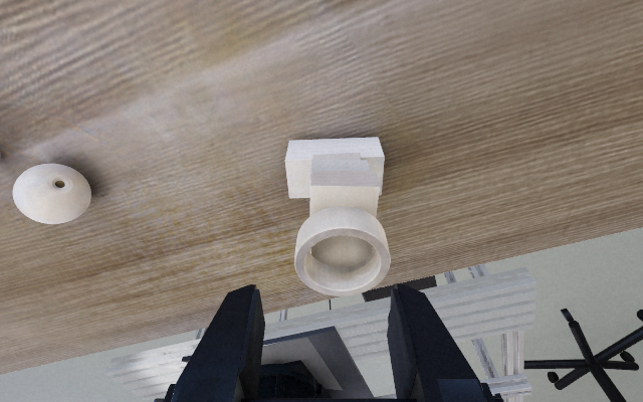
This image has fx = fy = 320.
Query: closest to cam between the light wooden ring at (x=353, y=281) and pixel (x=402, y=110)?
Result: The light wooden ring at (x=353, y=281).
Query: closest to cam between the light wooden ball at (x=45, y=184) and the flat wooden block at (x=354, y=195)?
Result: The flat wooden block.
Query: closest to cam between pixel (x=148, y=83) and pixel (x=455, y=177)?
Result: Pixel (x=148, y=83).
